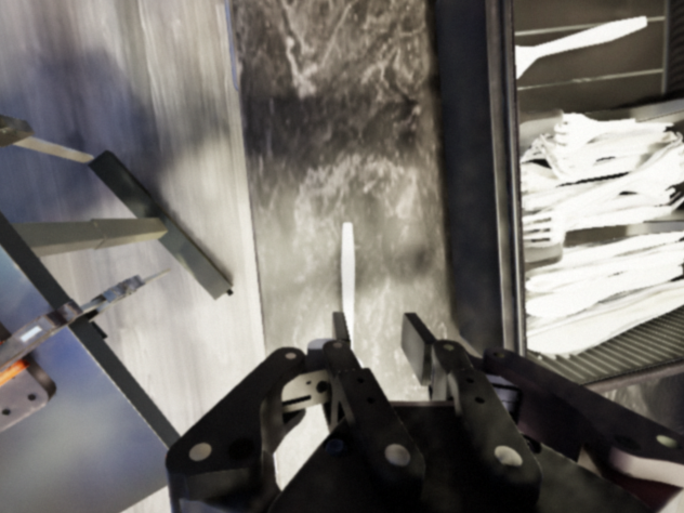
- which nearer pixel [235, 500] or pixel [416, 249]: pixel [235, 500]
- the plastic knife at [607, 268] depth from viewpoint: 236 millimeters
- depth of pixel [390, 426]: 73 millimeters
